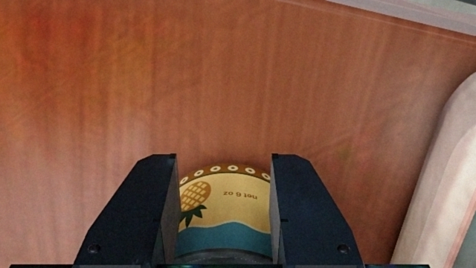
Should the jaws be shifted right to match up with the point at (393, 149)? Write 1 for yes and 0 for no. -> 1
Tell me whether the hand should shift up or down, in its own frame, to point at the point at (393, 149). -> down
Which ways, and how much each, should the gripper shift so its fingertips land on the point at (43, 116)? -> left: 0.07 m, then up: 0.00 m, then forward: 0.04 m
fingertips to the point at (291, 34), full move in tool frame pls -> right: 0.02 m, then up: 0.04 m, then forward: 0.04 m
